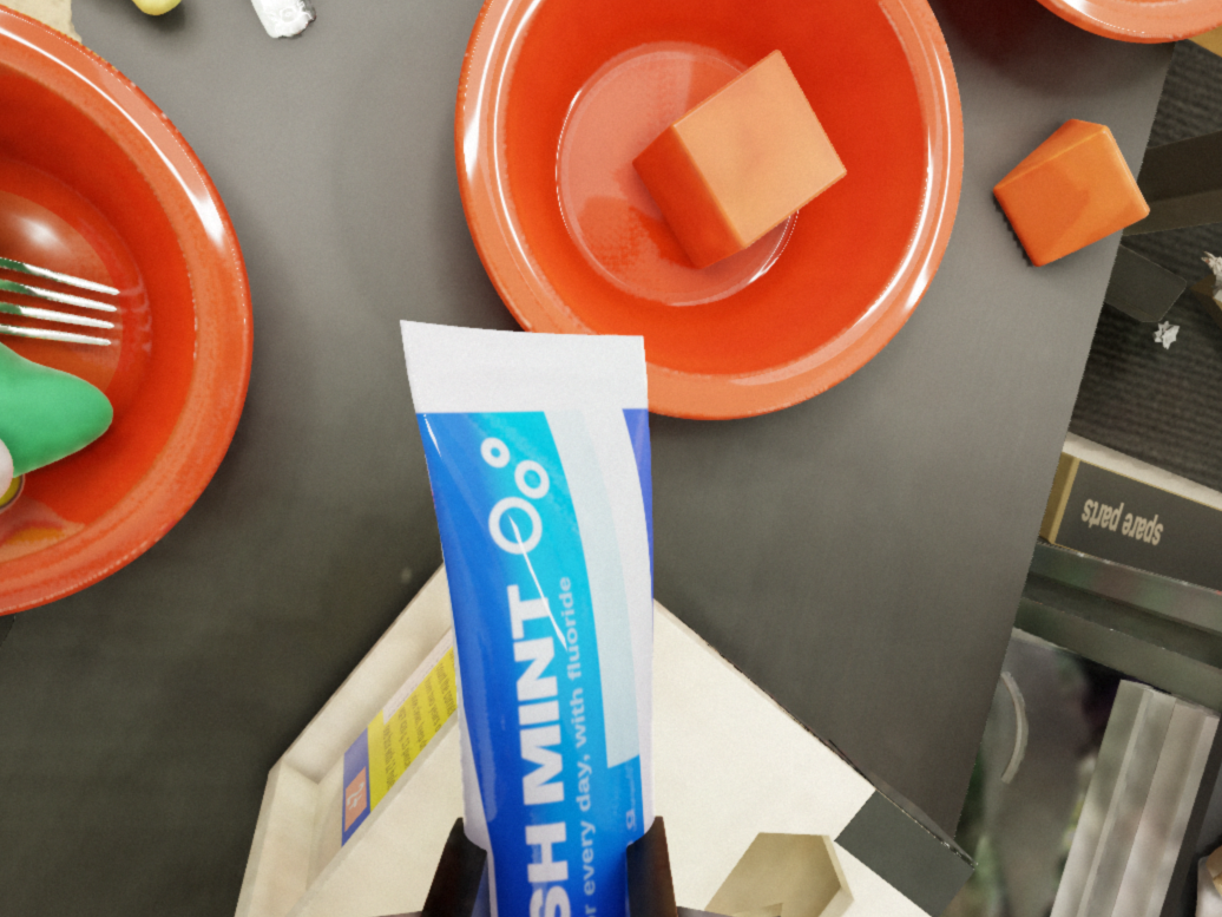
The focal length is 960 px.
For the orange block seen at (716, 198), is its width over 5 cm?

yes

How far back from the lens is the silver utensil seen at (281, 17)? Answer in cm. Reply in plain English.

The silver utensil seen at (281, 17) is at a depth of 32.2 cm.

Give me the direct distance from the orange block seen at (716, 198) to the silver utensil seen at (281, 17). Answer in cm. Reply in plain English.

The straight-line distance between the orange block seen at (716, 198) and the silver utensil seen at (281, 17) is 15.7 cm.

